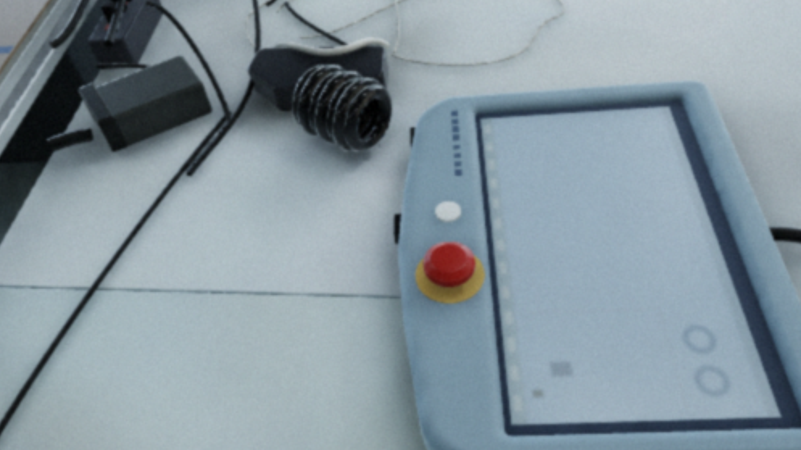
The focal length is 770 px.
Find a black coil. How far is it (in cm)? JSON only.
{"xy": [352, 110], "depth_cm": 57.3}
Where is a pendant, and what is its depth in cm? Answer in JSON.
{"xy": [614, 357], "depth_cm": 43.2}
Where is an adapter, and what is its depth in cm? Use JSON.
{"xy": [170, 81], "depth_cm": 66.1}
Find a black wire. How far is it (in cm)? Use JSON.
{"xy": [29, 379], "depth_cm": 50.6}
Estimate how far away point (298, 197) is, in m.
0.592
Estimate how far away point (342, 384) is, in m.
0.475
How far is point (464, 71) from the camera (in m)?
0.667
